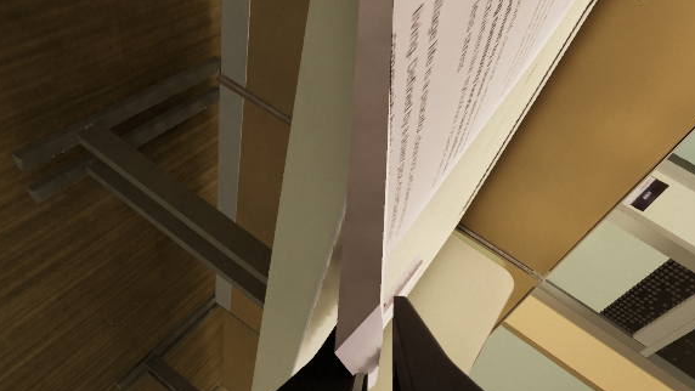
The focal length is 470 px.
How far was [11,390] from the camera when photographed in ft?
4.93

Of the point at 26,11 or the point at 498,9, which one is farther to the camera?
the point at 26,11

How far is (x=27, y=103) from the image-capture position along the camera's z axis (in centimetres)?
100.4

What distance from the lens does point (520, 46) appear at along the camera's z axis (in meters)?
0.21

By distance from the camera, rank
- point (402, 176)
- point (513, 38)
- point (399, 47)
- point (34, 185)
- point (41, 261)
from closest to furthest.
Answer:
point (399, 47)
point (402, 176)
point (513, 38)
point (34, 185)
point (41, 261)

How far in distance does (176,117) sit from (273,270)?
1.29 metres

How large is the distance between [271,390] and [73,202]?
118.7 centimetres

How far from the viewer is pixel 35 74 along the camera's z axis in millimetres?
983

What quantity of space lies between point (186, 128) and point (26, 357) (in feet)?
2.79

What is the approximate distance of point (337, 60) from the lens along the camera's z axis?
0.394 ft

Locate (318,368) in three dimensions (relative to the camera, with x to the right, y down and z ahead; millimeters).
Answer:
(-4, 27, 73)

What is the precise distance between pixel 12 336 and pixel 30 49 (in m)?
0.87

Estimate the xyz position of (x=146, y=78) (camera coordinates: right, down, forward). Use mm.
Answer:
(-516, -301, 1236)

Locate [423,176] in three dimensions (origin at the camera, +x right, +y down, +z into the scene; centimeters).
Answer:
(3.2, -0.8, 19.8)

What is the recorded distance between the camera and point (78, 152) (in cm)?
118.9

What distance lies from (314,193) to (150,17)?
1159mm

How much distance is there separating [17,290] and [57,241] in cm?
16.1

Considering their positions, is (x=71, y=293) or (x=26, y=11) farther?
(x=71, y=293)

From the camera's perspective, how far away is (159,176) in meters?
1.09

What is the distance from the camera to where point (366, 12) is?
64 millimetres

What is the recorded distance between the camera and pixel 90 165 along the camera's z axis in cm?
120.5

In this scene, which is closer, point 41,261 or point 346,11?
point 346,11

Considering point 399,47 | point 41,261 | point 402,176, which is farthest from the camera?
point 41,261
